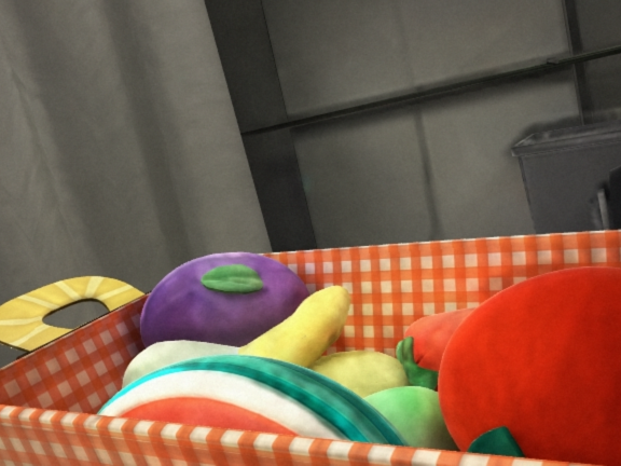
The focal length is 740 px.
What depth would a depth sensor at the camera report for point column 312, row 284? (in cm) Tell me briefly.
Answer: Measured from the camera, point column 312, row 284 is 37.3 cm away.
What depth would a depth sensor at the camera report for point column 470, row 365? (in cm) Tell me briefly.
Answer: Measured from the camera, point column 470, row 365 is 21.1 cm away.
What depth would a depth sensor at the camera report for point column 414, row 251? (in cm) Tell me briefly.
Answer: Measured from the camera, point column 414, row 251 is 34.0 cm away.
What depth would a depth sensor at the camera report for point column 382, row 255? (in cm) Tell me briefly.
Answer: Measured from the camera, point column 382, row 255 is 35.0 cm away.
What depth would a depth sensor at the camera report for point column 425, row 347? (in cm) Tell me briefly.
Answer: Measured from the camera, point column 425, row 347 is 28.9 cm away.
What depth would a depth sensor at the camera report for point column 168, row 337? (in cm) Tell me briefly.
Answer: Measured from the camera, point column 168, row 337 is 32.5 cm away.
